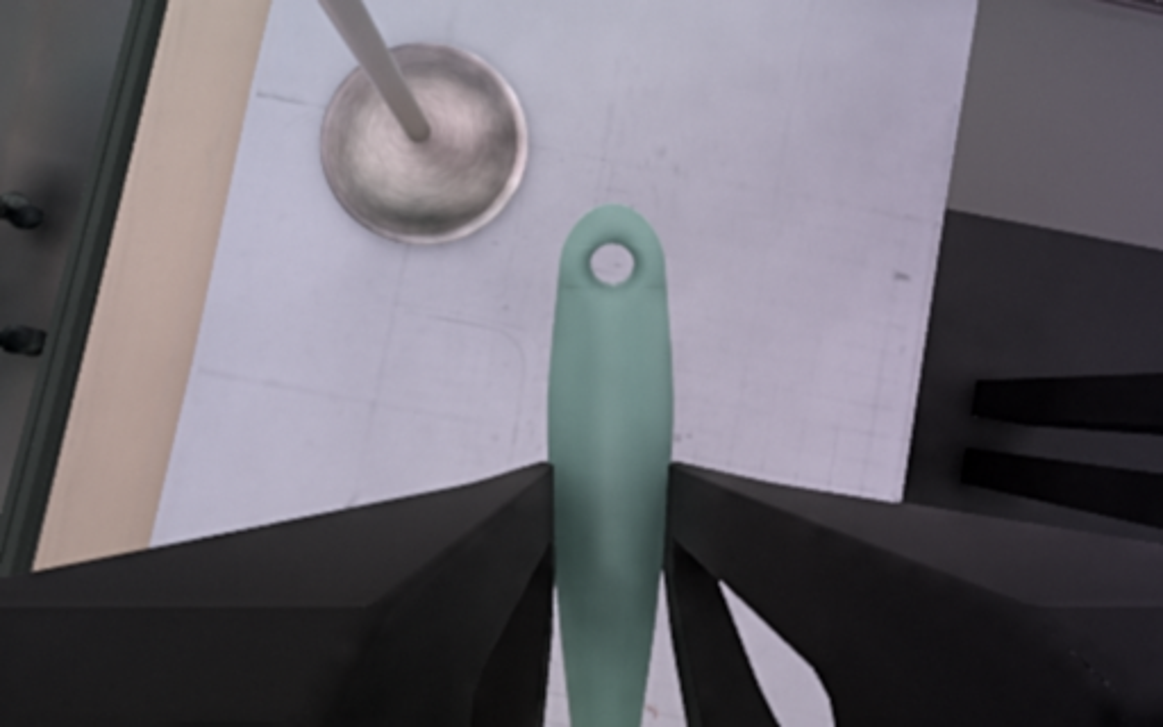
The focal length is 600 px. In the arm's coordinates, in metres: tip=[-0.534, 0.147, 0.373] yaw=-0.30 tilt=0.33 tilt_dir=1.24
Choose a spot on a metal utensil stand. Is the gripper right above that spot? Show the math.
Metal utensil stand: pixel (446, 148)
Where the gripper would land: (583, 418)
Error right in the image ≈ -0.093 m
Error up in the image ≈ 0.185 m
Image right, in the arm's axes = (cos(yaw), sin(yaw)) = (cos(-0.30), sin(-0.30)) = (0.955, -0.296)
Image up, in the arm's axes = (-sin(yaw), cos(yaw)) = (0.296, 0.955)
Move = error right × image right + error up × image up = -0.093 × (0.955, -0.296) + 0.185 × (0.296, 0.955) = (-0.034, 0.204) m
New position = tip + move = (-0.534, 0.147) + (-0.034, 0.204) = (-0.568, 0.351) m
Distance to move = √((-0.034)² + 0.204²) = 0.207 m
Lined up (within 0.02 m)? 0.207 ≥ 0.02, so no
